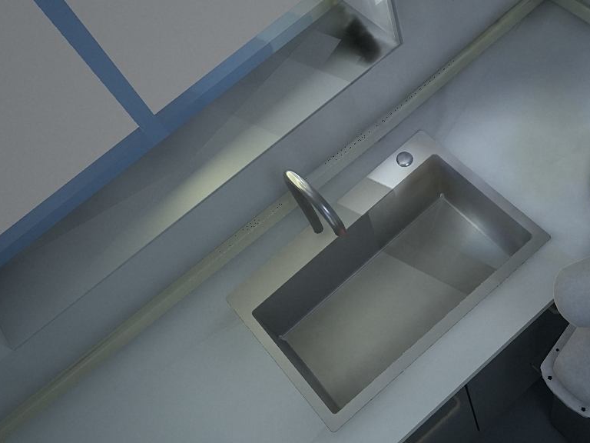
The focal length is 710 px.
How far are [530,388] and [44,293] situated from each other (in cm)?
142.8

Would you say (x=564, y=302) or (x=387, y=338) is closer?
(x=564, y=302)

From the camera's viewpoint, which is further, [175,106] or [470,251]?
[470,251]

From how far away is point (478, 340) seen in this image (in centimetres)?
144.2

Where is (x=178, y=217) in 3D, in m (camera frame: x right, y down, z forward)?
(-0.242, -0.009, 1.490)

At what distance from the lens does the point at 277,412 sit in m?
1.492

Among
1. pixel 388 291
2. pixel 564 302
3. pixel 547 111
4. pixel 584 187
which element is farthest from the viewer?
pixel 388 291

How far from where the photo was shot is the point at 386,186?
5.418ft

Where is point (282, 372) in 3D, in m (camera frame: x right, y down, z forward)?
(-0.027, 0.323, 1.528)

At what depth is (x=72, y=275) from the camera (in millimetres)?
1499

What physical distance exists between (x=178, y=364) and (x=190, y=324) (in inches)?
3.77

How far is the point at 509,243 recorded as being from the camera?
165.8 centimetres

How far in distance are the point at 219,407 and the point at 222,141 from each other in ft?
1.874

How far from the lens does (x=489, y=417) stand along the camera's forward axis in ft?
6.424

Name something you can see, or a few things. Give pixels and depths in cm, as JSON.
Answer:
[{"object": "sink", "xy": [337, 291], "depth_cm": 178.0}]

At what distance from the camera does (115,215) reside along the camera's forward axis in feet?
5.043

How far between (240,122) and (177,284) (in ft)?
1.316

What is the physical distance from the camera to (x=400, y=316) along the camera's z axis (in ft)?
5.598
